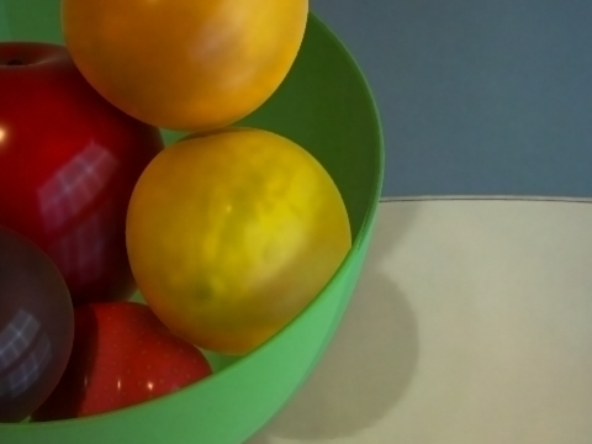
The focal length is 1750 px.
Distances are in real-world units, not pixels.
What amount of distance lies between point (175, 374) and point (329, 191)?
5.7 centimetres

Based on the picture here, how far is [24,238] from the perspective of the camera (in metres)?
0.402

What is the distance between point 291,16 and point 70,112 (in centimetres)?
5.9

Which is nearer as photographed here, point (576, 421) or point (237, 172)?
point (237, 172)

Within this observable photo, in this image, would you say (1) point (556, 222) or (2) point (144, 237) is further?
(1) point (556, 222)

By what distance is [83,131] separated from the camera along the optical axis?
0.425 m

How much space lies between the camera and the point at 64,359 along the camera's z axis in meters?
0.399

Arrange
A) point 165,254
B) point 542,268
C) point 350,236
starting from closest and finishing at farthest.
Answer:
point 165,254
point 350,236
point 542,268

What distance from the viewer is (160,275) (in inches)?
15.96

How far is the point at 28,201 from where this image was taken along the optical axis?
0.420 meters

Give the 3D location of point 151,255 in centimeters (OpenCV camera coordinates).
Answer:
(-3.4, 0.8, 40.7)

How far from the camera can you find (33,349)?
38.7 cm

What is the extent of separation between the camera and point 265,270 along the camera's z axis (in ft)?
1.314

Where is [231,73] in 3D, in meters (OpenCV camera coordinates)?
(-0.015, -0.034, 0.406)

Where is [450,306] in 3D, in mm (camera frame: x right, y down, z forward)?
(43, 24, 489)

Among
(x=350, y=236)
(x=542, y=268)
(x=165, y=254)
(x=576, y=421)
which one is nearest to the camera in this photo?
(x=165, y=254)

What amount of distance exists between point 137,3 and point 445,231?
0.144 metres

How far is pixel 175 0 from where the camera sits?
1.309 feet

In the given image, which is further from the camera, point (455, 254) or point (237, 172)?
point (455, 254)

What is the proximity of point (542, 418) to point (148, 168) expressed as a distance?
12.8 centimetres

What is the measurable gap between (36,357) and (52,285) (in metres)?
0.017

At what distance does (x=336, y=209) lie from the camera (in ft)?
1.378

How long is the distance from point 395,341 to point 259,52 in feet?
0.358
